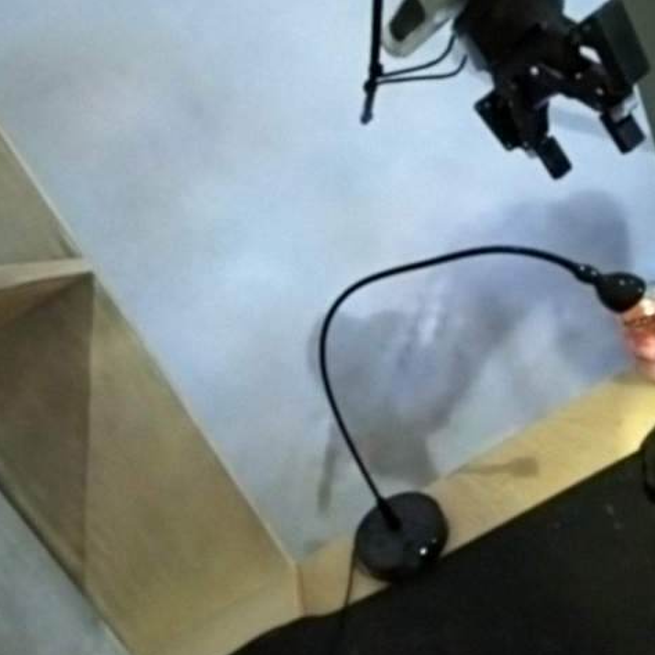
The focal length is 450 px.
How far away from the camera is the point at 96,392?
1.703 feet

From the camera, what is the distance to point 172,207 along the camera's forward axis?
0.84m

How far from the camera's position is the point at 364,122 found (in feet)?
1.30

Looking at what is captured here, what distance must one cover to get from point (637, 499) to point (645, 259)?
2.510 ft

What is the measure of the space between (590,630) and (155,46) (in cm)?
101.6

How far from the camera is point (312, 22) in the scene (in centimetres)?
83.0

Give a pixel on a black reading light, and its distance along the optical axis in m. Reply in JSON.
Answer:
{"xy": [378, 542], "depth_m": 0.561}

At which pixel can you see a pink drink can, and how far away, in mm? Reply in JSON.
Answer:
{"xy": [652, 323], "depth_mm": 558}

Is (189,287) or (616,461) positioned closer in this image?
(616,461)

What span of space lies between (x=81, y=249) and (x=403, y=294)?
63.6 centimetres

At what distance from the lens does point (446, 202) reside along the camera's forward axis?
93.5cm

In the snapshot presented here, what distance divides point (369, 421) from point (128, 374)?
0.58 meters

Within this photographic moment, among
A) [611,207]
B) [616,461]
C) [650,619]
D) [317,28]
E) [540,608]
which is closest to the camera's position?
[650,619]

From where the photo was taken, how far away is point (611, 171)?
988 millimetres

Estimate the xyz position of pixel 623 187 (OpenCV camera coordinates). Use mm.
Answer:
(640, -307, 999)

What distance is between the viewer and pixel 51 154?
0.79 metres

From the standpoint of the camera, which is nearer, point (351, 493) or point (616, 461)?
point (616, 461)

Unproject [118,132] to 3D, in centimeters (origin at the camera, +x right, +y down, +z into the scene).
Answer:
(-39.4, -36.7, 80.1)

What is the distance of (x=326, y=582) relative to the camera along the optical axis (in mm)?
579
